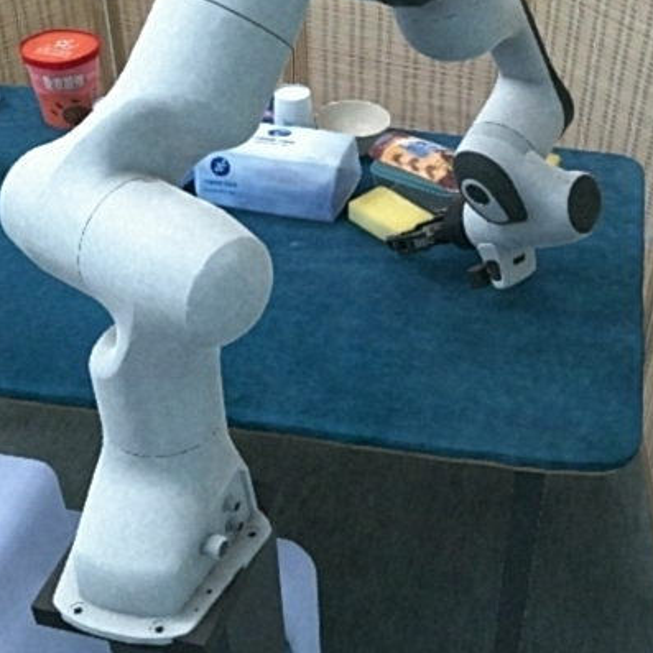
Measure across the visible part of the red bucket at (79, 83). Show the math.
Real span: about 9.4 cm
Opposite edges: (38, 97), (100, 91)
Apparent span = sqrt((100 - 38)^2 + (97 - 91)^2) = 62 px
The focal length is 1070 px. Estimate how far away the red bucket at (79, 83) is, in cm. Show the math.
Distance from the camera = focal length * real span / apparent span = 1070 * 9.4 / 62 = 162.2 cm
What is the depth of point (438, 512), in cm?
213.2
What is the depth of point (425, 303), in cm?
140.9
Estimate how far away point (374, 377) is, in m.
1.293
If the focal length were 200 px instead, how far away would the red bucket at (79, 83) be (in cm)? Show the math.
Distance from the camera = focal length * real span / apparent span = 200 * 9.4 / 62 = 30.3 cm
